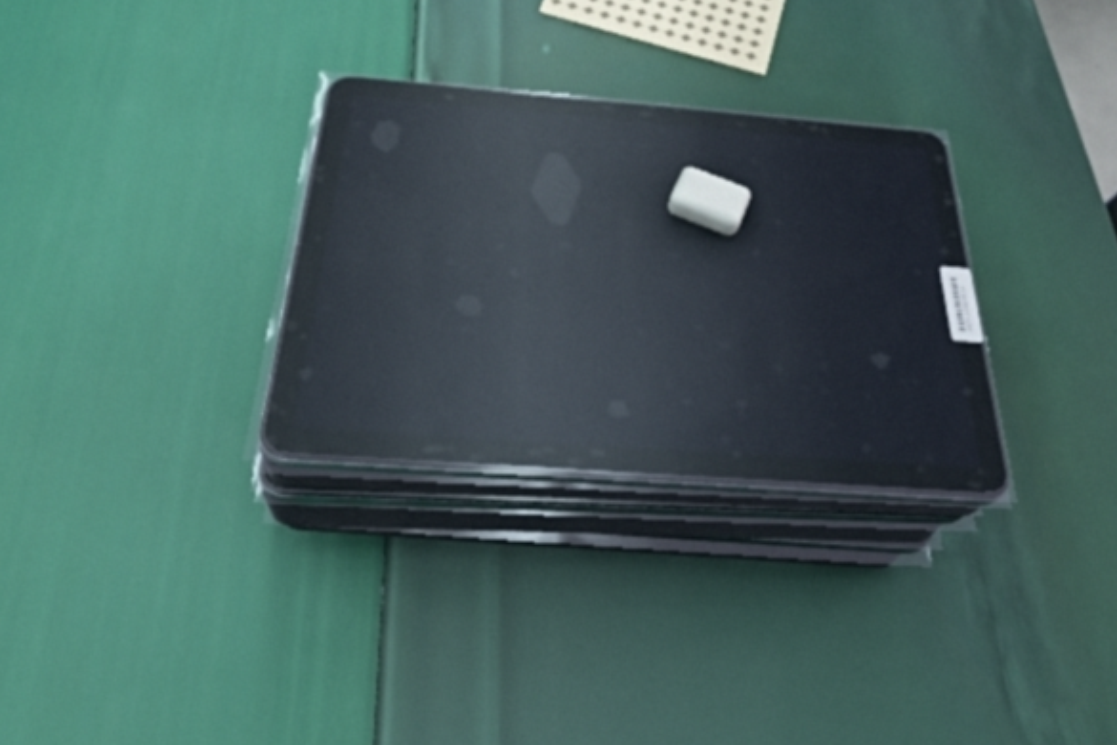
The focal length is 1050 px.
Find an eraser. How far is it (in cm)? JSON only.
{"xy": [728, 197], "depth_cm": 37.3}
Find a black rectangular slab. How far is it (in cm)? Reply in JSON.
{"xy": [403, 327], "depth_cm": 34.2}
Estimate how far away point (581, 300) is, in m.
0.356
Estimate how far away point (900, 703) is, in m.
0.391
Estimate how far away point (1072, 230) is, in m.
0.517
